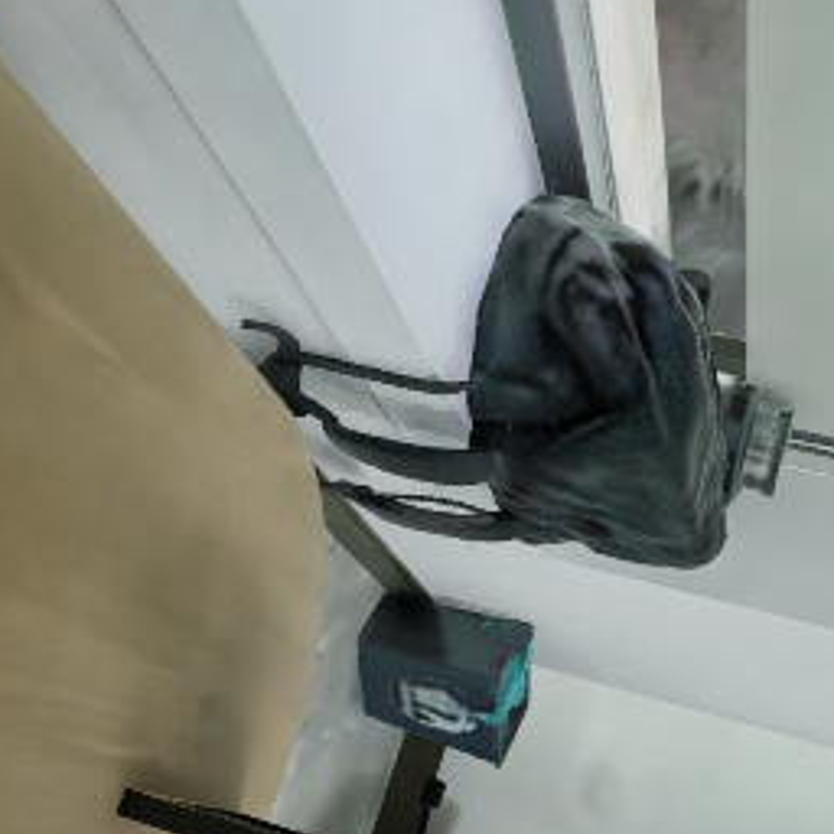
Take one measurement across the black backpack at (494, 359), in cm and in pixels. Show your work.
Real size ≈ 36.1 cm
Opposite edges: (469, 540), (515, 212)
Size in pixels = √((515 - 469)² + (540 - 212)²) = 331 px
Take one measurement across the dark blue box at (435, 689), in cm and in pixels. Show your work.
Real size ≈ 26.9 cm
Opposite edges: (417, 735), (468, 609)
Size in pixels = √((468 - 417)² + (735 - 609)²) = 136 px
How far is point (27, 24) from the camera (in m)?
0.757
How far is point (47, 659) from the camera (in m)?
0.526
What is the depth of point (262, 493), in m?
0.689
